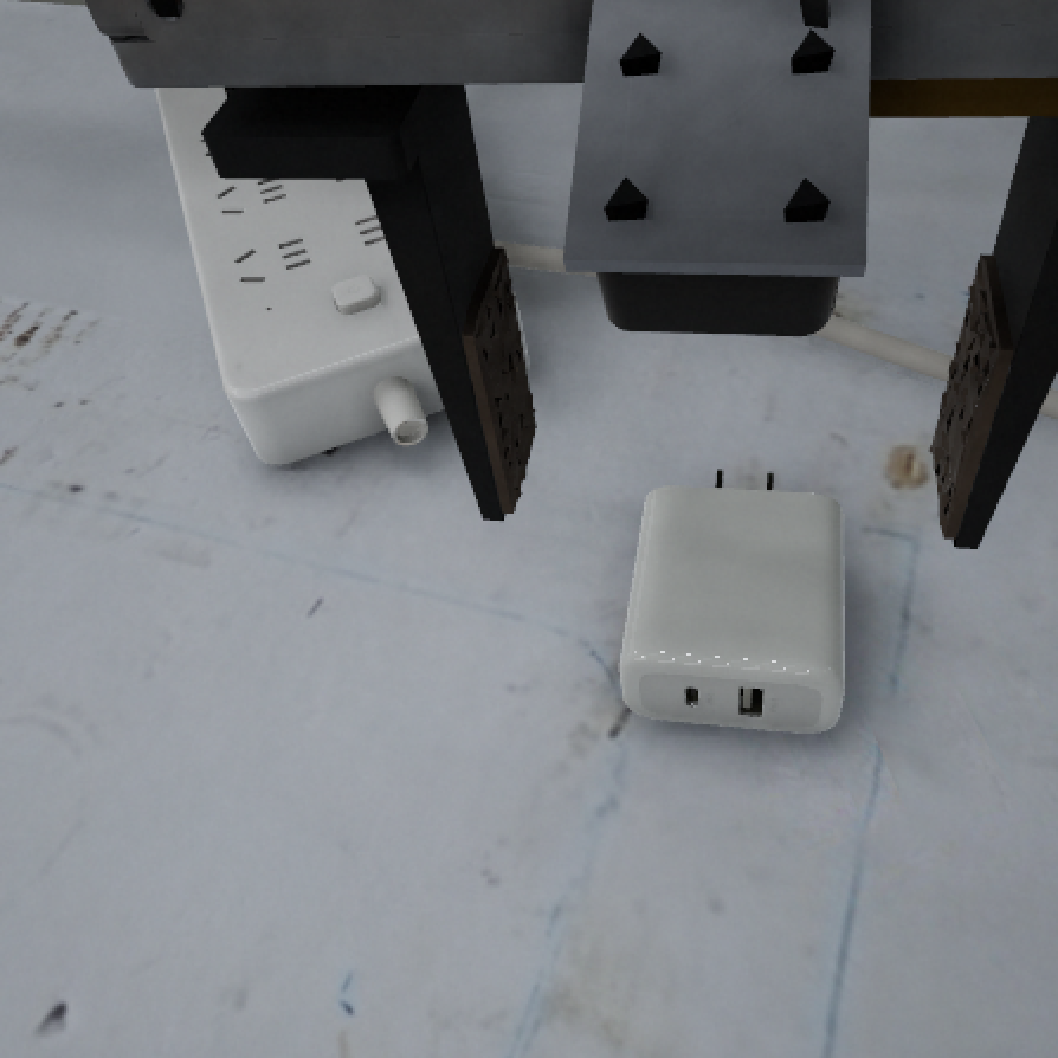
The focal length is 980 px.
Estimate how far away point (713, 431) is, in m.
0.281
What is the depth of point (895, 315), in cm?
30.6
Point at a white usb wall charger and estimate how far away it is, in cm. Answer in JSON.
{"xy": [751, 663], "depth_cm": 20.0}
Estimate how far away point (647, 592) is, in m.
0.214
